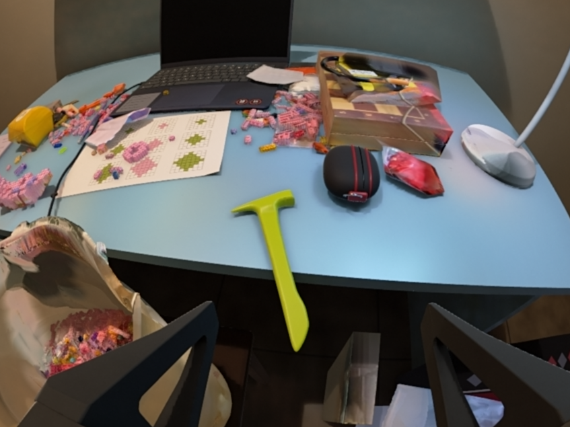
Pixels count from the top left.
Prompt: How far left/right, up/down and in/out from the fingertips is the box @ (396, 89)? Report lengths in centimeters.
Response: 11.1 cm to the right; 10.5 cm up; 34.2 cm forward

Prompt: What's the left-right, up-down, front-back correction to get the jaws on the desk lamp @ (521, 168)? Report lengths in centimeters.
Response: 31.9 cm to the right; 1.5 cm up; 28.5 cm forward

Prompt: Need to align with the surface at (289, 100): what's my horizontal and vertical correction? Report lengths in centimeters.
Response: 5.1 cm to the left; 8.4 cm up

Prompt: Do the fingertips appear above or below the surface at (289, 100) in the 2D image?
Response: below

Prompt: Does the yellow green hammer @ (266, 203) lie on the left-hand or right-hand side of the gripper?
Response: left

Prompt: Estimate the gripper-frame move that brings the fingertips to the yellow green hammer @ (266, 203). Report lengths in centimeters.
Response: 5.5 cm to the left; 2.1 cm down; 18.7 cm forward

